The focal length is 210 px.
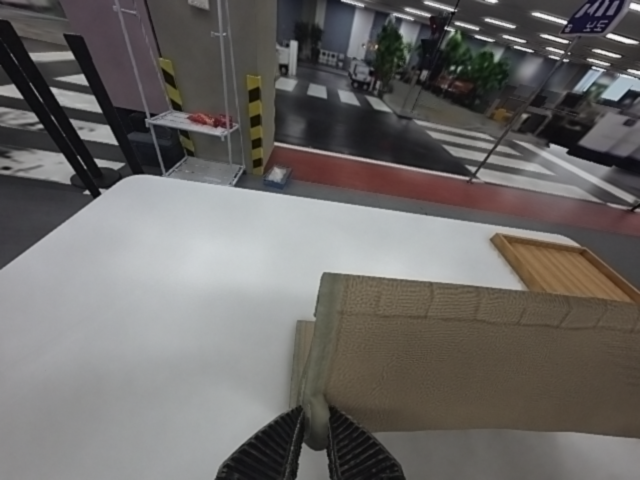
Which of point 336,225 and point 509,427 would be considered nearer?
point 509,427

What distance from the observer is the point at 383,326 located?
0.11m

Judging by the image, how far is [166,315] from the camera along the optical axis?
0.27 meters

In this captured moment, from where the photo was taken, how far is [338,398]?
0.12 meters

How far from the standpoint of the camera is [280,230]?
418 mm

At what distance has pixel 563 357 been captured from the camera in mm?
134

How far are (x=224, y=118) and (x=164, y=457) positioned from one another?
6.223 feet

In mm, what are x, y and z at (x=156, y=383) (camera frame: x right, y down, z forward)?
(-175, 154, 221)

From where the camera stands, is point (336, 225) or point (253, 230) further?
point (336, 225)

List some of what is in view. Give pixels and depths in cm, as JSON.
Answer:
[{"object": "post", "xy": [106, 107], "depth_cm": 127.9}, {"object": "rack", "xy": [189, 125], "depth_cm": 152.9}, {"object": "beige towel", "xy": [561, 372], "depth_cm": 13.8}, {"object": "wooden tray", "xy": [496, 237], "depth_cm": 51.2}]

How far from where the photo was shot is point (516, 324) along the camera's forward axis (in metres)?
0.12

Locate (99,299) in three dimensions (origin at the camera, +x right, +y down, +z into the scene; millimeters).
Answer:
(-288, 78, 269)

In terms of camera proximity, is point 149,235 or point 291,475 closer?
point 291,475

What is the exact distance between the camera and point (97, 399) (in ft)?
0.67

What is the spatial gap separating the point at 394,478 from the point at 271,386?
0.20 meters

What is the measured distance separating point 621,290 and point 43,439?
0.97 metres

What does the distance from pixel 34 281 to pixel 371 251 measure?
1.655 ft

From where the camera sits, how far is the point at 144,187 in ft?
1.43
